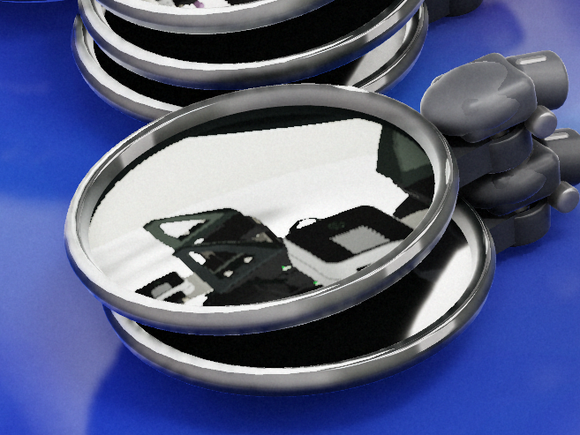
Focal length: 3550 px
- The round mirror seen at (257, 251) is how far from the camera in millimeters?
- About 702 millimetres.
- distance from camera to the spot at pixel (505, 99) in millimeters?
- Roughly 725 millimetres.
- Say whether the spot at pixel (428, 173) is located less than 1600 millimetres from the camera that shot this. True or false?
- True.
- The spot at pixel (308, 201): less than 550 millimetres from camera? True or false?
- False.
